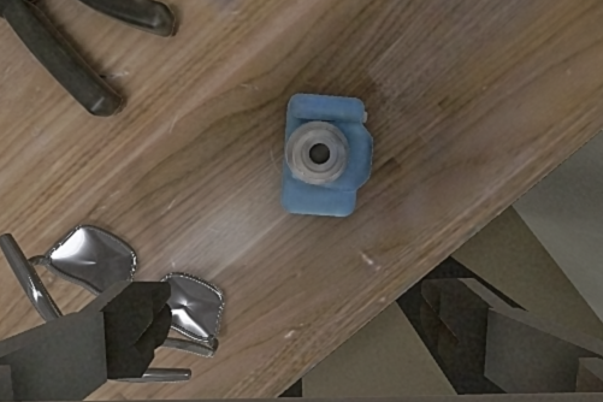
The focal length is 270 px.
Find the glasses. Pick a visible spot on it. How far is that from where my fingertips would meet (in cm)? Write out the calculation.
Where the fingertips would meet: at (297, 299), depth ≈ 8.6 cm
Glasses: at (99, 258), depth ≈ 20.2 cm
Forward = object depth - fingertip depth = 20.2 - 8.6 = 11.6 cm
Right of the fingertips ≈ -14.8 cm
Down from the fingertips ≈ 2.8 cm
Straight-line distance = √(forward² + right² + down²) = √(11.6² + (-14.8)² + 2.8²) = 19.0 cm
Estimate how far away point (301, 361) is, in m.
0.215
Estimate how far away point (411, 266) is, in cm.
21.2
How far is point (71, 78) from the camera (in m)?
0.177
